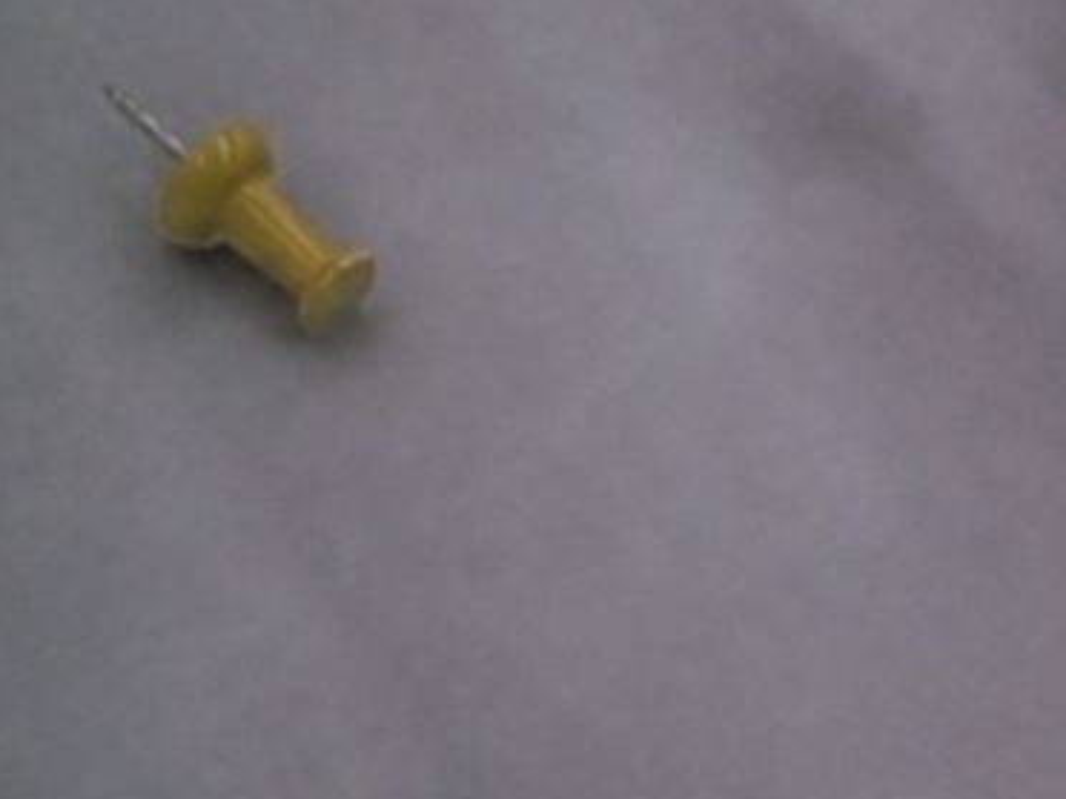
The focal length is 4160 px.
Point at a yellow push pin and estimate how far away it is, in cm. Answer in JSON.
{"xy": [207, 193], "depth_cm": 25.9}
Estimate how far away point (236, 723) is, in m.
0.238
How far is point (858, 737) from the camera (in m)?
0.245
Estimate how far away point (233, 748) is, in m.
0.237
